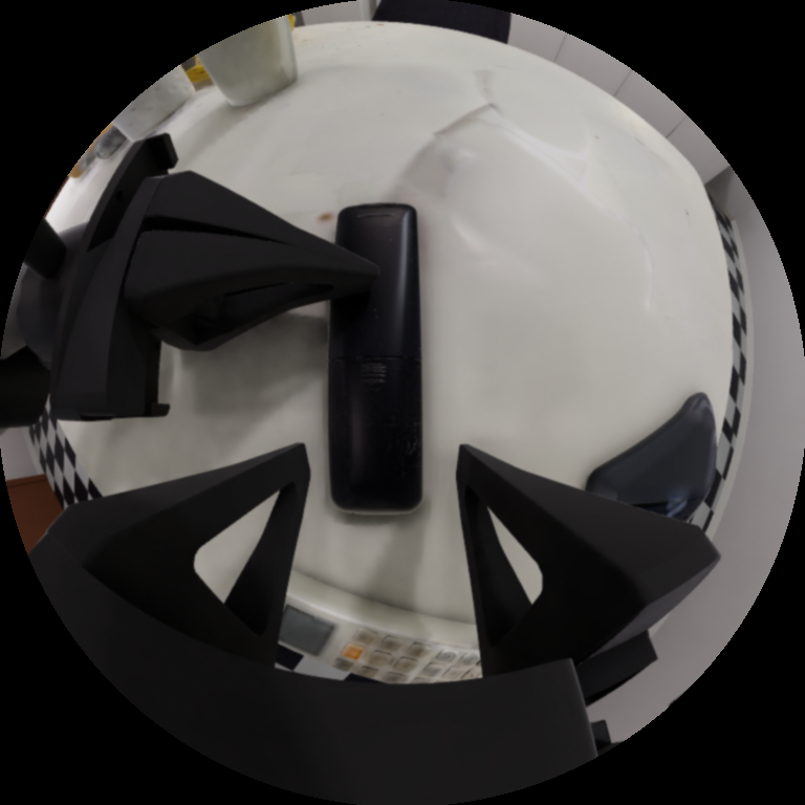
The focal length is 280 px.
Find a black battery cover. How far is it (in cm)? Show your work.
Location: (388, 422)
Opposite edges: (375, 357), (375, 514)
Apparent size = 514 - 357 = 157 px
True size ≈ 5.9 cm
Distance = focal length · true size / apparent size = 280 · 5.9 / 157 = 10.5 cm
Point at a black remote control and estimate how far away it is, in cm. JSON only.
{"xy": [356, 319], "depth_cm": 10.1}
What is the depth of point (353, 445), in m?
0.098
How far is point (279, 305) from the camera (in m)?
0.093
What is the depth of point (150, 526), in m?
0.025
